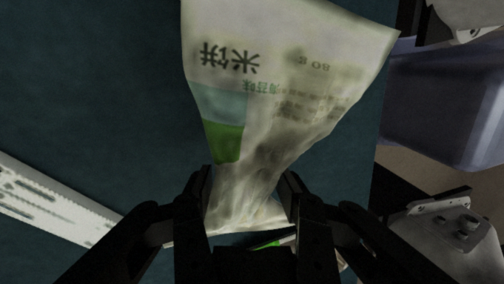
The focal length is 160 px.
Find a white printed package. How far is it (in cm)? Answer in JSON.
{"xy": [302, 53], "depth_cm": 8.3}
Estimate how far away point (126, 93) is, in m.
0.192
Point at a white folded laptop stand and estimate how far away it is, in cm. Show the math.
Position in the image: (23, 203)
Edge pixels: (16, 218), (41, 172)
Span in pixels = √((41 - 16)² + (218 - 172)²) = 52 px
Physical span ≈ 6.6 cm
Depth = focal length · physical span / span in pixels = 160 · 6.6 / 52 = 20.3 cm
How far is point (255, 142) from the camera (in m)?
0.091
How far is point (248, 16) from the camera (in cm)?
7.5
